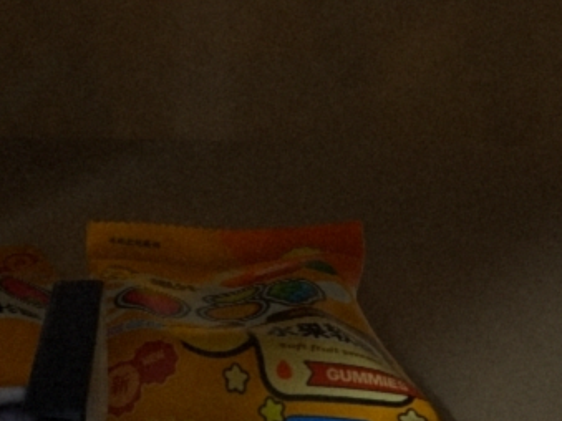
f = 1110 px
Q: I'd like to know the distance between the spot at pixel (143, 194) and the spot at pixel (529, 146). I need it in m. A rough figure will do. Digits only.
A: 0.20
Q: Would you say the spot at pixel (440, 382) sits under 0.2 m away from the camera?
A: no
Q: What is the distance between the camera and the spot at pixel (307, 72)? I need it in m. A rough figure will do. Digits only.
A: 0.54
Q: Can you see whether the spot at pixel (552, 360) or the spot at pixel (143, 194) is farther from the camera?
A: spot at pixel (143, 194)
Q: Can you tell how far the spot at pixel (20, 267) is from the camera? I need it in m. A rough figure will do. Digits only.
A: 0.36
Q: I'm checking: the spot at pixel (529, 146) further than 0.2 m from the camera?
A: yes
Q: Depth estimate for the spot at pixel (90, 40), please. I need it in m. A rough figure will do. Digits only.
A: 0.54
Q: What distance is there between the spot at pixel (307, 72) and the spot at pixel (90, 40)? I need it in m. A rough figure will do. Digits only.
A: 0.11
